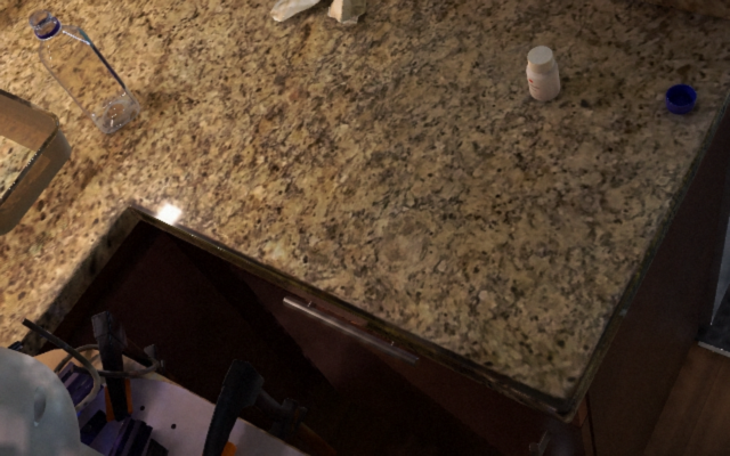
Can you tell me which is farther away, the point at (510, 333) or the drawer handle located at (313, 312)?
The drawer handle located at (313, 312)
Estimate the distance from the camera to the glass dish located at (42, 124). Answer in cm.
108.9 centimeters
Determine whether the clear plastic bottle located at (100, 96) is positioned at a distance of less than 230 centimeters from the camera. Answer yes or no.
Yes
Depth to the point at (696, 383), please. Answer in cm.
154.9 centimeters
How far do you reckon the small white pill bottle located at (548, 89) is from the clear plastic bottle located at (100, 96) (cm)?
53.7 centimeters
